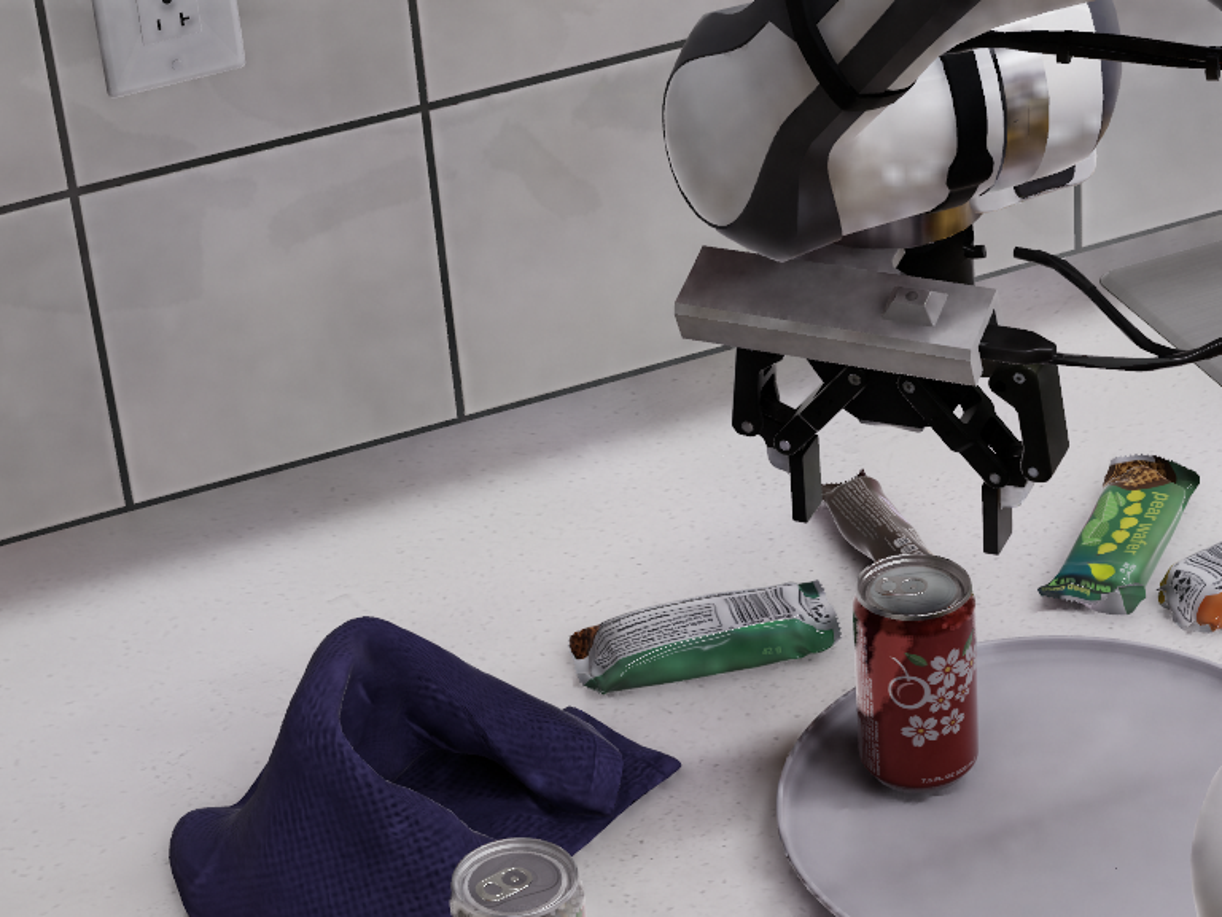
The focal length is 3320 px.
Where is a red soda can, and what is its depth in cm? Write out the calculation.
Position in the image: (918, 594)
Endpoints: (913, 554), (918, 792)
Size in the image = √((918 - 913)² + (792 - 554)²) = 238 px
True size ≈ 11.3 cm
Depth = focal length × true size / size in the image = 3320 × 11.3 / 238 = 157.6 cm
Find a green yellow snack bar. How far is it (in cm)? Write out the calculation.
Position in the image: (1141, 486)
Endpoints: (1089, 517), (1161, 558)
Size in the image = √((1161 - 1089)² + (558 - 517)²) = 83 px
True size ≈ 4.2 cm
Depth = focal length × true size / size in the image = 3320 × 4.2 / 83 = 168.0 cm
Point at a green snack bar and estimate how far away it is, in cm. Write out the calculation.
Position in the image: (649, 645)
Endpoints: (573, 659), (835, 612)
Size in the image = √((835 - 573)² + (659 - 612)²) = 266 px
True size ≈ 13.7 cm
Depth = focal length × true size / size in the image = 3320 × 13.7 / 266 = 171.0 cm
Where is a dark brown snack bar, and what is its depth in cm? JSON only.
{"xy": [864, 518], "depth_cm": 175.9}
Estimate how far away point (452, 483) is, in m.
1.884
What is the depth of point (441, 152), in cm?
185.2
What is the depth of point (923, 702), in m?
1.552
